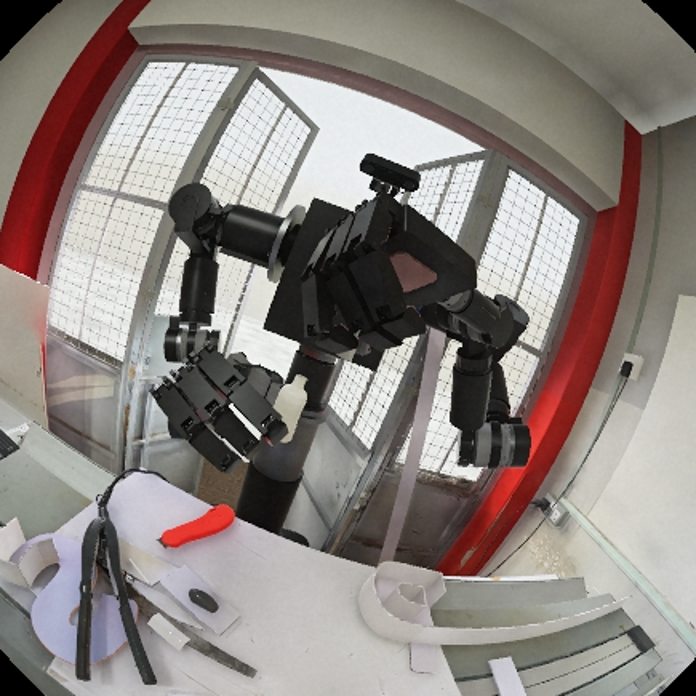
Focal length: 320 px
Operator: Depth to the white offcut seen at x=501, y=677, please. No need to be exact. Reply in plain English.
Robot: I'd estimate 10 in.
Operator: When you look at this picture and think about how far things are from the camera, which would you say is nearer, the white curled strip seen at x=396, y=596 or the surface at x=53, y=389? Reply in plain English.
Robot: The closer one is the white curled strip seen at x=396, y=596.
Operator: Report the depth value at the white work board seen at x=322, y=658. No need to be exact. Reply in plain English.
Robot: Depth: 11 in.
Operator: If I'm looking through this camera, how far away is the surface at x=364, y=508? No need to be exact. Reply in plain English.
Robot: Roughly 49 in.
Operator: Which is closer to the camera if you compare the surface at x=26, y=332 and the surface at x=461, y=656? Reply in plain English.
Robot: The surface at x=461, y=656 is nearer the lens.
